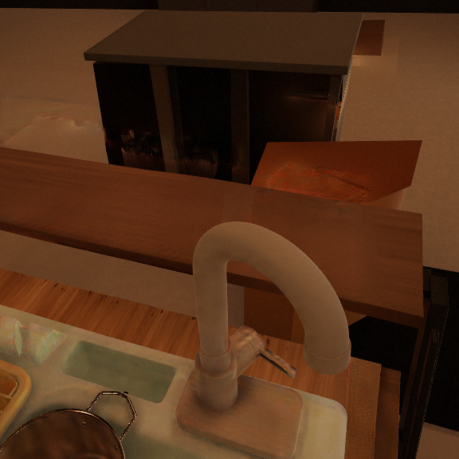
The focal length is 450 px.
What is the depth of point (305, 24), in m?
1.403
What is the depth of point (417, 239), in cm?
45.7
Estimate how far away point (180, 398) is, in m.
0.334
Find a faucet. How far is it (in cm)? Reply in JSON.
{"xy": [258, 406], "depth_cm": 32.3}
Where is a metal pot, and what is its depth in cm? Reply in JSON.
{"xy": [51, 430], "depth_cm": 34.3}
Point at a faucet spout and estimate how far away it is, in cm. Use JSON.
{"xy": [288, 276], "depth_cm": 19.2}
